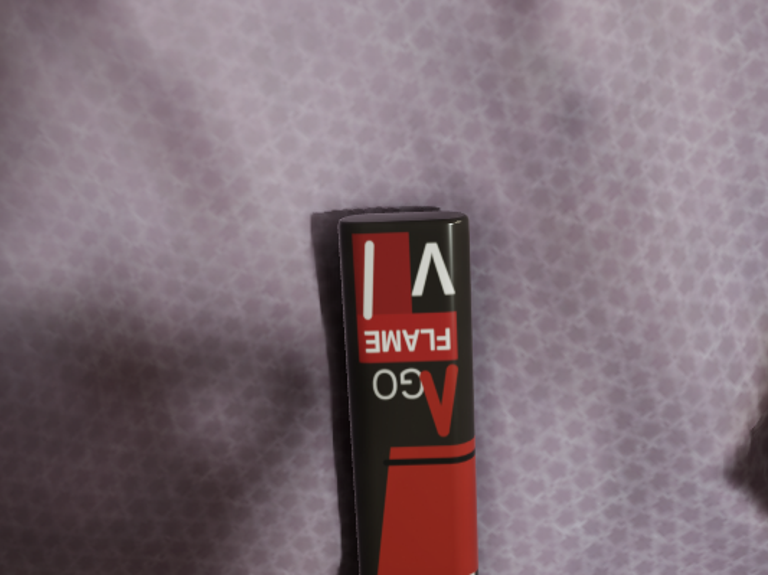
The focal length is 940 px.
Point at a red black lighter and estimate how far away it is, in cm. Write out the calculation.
Pixel: (395, 401)
Endpoints: (348, 396), (473, 392)
Apparent size = sqrt((473 - 348)**2 + (396 - 392)**2) = 125 px
Real size ~ 2.3 cm
Depth = focal length * real size / apparent size = 940 * 2.3 / 125 = 17.3 cm
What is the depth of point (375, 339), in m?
0.172
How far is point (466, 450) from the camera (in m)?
0.178
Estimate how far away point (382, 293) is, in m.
0.170
